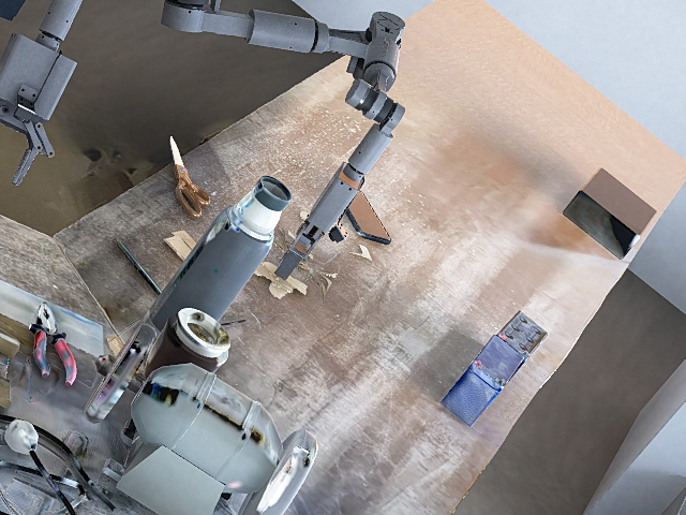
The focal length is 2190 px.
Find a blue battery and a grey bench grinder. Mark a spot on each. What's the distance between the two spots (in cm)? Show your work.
Blue battery: pixel (460, 397), depth ≈ 370.7 cm
Grey bench grinder: pixel (194, 438), depth ≈ 294.8 cm
Offset in the image plane ≈ 39.9 cm
Depth offset = 370.7 - 294.8 = 75.9 cm
Straight-line distance = √(offset in the image plane² + depth offset²) = √(39.9² + 75.9²) = 85.7 cm
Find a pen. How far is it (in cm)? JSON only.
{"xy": [144, 275], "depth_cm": 345.5}
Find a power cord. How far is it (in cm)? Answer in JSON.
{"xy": [21, 440], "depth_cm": 287.7}
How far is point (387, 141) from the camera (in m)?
3.619
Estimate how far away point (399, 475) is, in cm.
344.8
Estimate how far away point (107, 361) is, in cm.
297.9
